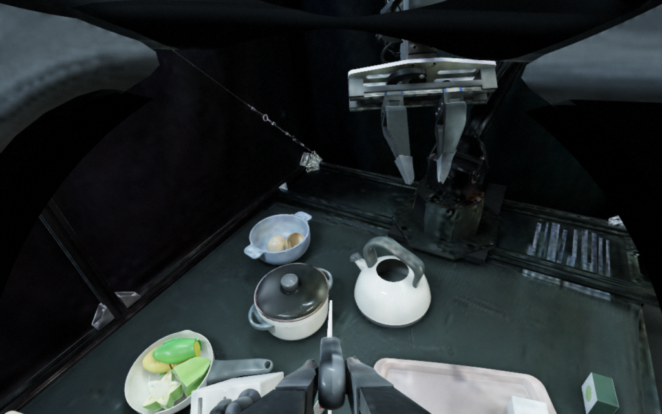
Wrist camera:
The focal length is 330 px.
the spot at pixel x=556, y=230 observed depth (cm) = 67.7
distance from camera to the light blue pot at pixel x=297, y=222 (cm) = 70.9
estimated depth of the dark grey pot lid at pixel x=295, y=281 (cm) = 50.9
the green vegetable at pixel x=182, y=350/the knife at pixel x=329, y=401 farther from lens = green vegetable
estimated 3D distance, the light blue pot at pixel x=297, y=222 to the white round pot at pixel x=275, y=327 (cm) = 25.9
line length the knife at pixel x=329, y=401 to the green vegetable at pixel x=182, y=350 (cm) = 43.3
